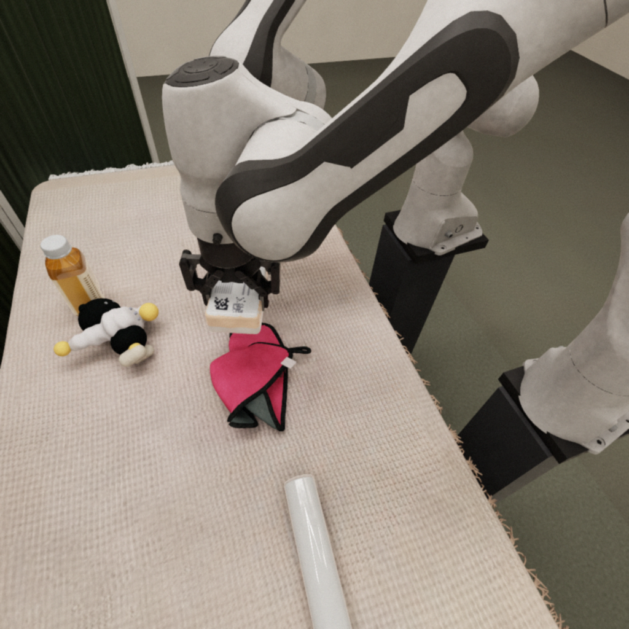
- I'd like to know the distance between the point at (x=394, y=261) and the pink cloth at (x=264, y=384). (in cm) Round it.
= 53
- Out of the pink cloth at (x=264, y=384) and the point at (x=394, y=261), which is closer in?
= pink cloth at (x=264, y=384)
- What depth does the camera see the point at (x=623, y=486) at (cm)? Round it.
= 135
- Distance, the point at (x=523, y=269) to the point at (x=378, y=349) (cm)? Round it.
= 156
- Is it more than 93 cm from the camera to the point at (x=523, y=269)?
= Yes.
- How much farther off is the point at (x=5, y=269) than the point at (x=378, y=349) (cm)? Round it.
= 45
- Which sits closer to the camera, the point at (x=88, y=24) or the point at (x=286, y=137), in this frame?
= point at (x=286, y=137)
